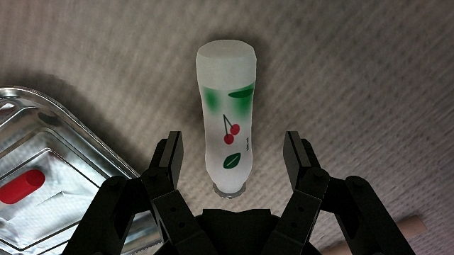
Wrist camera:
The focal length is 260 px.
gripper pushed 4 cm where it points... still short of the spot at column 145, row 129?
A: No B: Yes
A
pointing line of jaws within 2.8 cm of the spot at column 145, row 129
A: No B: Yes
A
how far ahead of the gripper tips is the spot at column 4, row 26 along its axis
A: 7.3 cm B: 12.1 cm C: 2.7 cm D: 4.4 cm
C
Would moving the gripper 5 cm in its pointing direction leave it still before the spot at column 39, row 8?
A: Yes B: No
B
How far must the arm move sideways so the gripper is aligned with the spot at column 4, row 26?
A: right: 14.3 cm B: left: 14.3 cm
B
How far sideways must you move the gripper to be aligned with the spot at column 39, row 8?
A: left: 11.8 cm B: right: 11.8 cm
A
